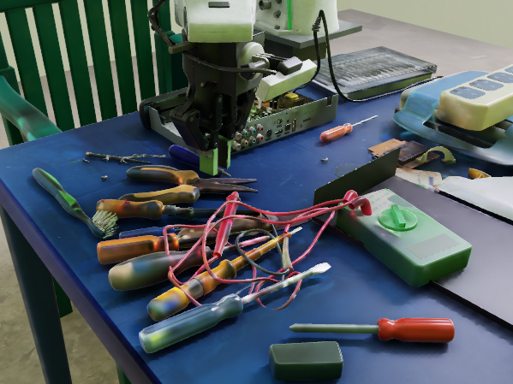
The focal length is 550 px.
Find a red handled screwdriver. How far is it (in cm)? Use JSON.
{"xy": [416, 329], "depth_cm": 45.7}
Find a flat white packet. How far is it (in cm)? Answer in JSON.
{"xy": [496, 192], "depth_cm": 63.0}
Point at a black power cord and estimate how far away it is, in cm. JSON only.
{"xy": [317, 26], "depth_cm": 79.6}
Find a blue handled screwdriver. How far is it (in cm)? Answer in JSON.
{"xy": [177, 150], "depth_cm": 73.5}
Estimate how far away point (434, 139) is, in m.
0.737
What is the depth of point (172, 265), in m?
0.527
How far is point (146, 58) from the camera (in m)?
1.336
